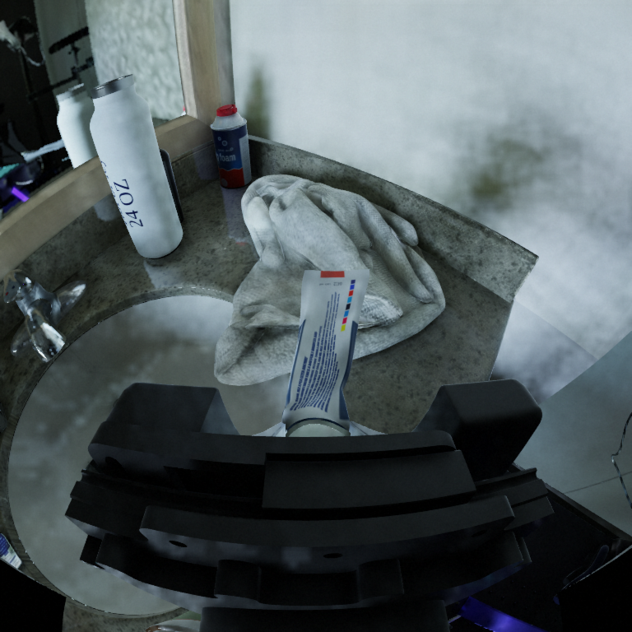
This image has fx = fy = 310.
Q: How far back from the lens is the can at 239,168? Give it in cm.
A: Around 48.4 cm.
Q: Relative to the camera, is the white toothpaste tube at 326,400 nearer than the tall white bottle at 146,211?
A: yes
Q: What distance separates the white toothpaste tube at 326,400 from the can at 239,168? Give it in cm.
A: ~46.6 cm
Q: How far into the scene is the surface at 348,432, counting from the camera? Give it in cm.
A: It's 14.3 cm away.
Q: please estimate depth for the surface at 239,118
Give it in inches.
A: Somewhere near 16.8 in.
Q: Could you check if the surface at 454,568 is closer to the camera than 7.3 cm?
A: yes
